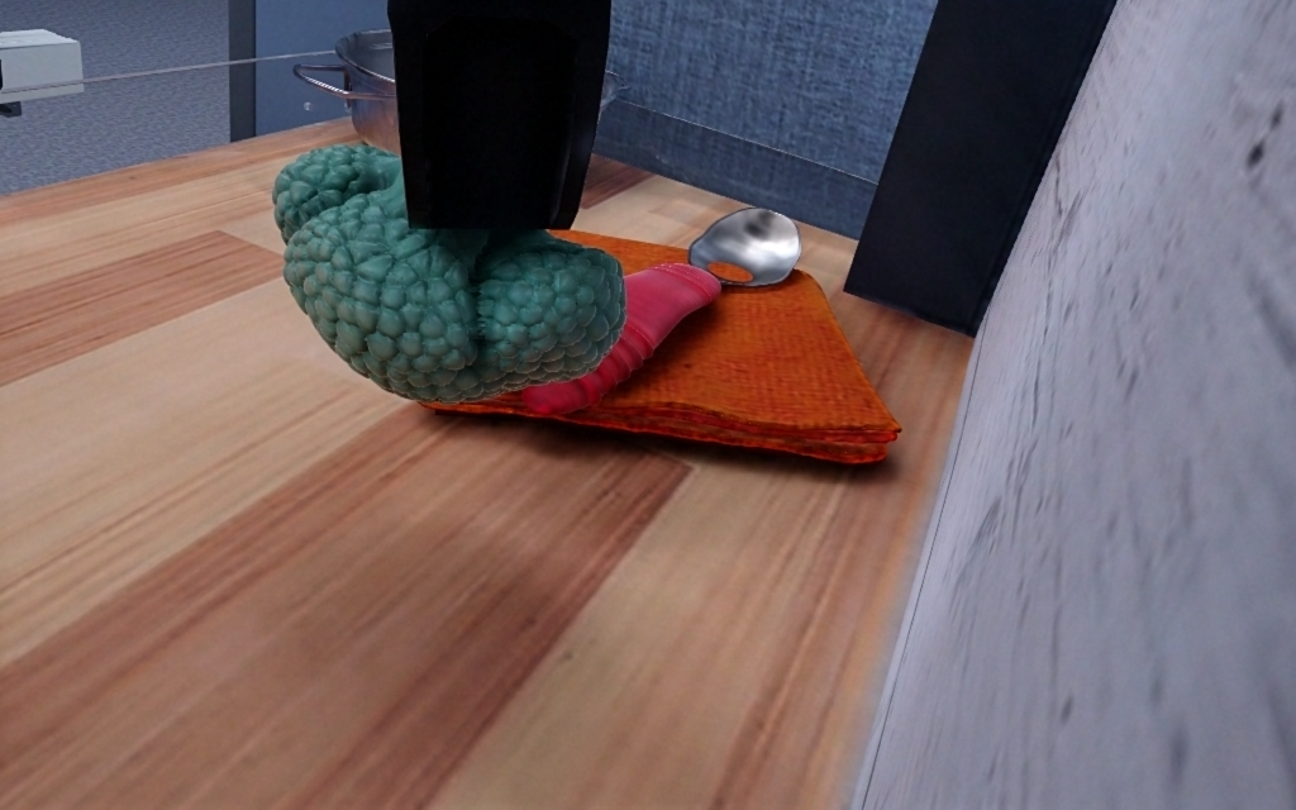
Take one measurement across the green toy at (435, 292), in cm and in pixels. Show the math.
Actual span ≈ 5.2 cm
Edge pixels: (274, 219), (597, 367)
Span in pixels = √((597 - 274)² + (367 - 219)²) = 355 px
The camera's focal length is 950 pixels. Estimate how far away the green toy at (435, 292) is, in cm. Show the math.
Distance from the camera = focal length · actual span / span in pixels = 950 · 5.2 / 355 = 13.9 cm
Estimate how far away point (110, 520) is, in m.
0.159
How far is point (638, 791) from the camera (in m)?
0.134
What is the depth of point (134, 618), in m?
0.142
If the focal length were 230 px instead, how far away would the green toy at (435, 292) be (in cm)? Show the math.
Distance from the camera = focal length · actual span / span in pixels = 230 · 5.2 / 355 = 3.4 cm
